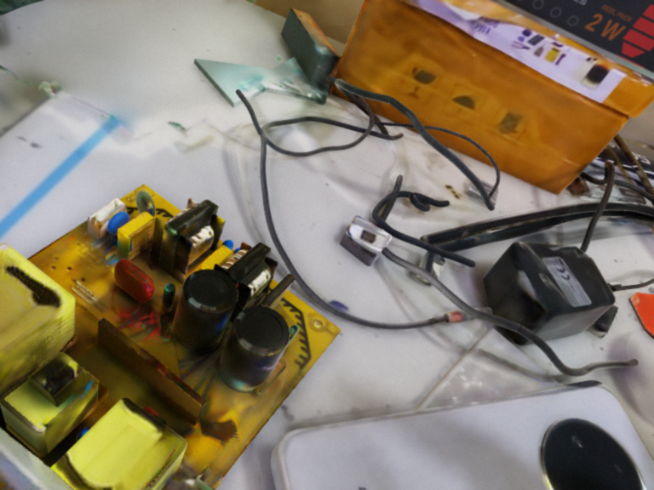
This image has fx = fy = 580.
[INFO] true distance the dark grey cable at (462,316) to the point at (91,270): 7.0 in
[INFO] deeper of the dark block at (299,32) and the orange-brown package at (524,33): the dark block
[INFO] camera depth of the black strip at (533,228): 14.2 in
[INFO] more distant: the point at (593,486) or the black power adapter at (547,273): the black power adapter at (547,273)
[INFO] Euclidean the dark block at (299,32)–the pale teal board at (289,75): 1.3 in
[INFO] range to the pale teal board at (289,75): 15.3 in
